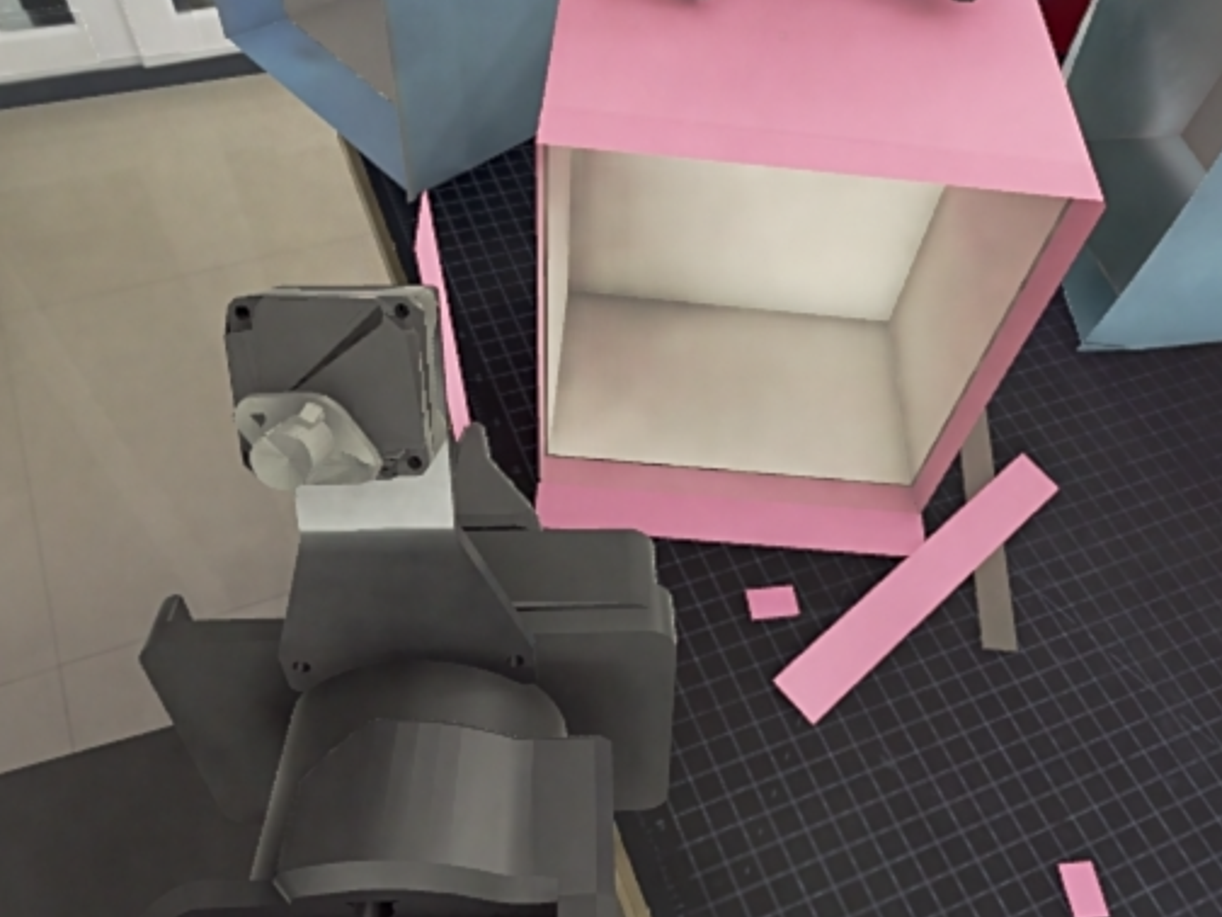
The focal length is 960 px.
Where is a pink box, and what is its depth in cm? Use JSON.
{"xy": [762, 192], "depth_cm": 38.7}
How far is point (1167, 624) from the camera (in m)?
0.38
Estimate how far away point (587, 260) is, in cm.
42.0
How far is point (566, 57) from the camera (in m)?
0.27
